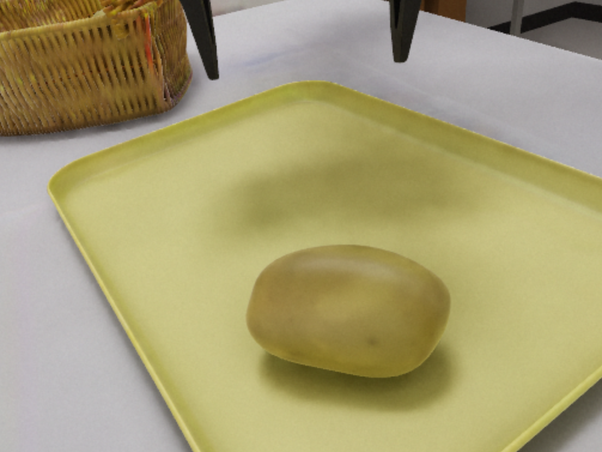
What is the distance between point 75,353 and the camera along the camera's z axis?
21.6cm

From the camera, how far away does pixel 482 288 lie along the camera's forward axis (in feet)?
0.71

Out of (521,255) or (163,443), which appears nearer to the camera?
(163,443)

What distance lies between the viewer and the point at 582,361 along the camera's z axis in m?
0.18

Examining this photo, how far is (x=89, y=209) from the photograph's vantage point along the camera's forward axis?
0.31 meters

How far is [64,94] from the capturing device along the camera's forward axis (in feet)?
1.32

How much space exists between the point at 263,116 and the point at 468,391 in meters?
0.27

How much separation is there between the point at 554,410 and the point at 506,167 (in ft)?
0.54

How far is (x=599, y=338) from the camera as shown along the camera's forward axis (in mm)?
190

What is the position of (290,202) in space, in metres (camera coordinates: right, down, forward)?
(-0.006, -0.013, 0.291)

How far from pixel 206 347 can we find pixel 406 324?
0.284 ft

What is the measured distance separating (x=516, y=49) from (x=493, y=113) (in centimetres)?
13.6

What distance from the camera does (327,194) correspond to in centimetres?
29.2

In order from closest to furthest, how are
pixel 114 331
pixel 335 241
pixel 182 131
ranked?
pixel 114 331 → pixel 335 241 → pixel 182 131

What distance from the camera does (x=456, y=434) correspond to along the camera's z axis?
165 millimetres

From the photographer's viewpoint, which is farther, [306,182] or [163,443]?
[306,182]

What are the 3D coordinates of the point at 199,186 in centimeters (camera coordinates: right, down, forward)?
(-6.2, -2.4, 31.7)

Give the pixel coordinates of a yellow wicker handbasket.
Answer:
(150, 59)
